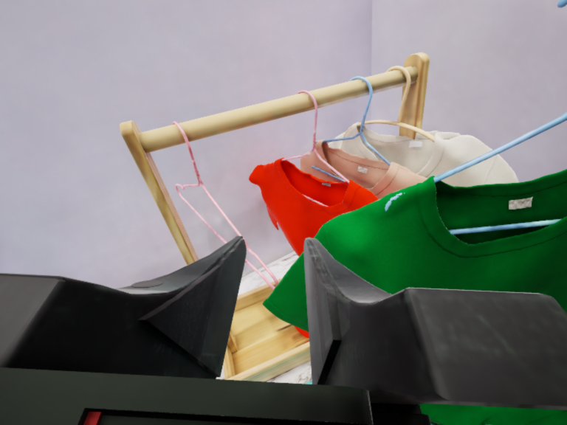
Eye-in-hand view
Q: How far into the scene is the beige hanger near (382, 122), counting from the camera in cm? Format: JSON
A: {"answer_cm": 53.0}
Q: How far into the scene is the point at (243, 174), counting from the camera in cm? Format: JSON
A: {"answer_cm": 77.2}
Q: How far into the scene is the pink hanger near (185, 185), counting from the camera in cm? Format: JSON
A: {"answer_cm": 52.9}
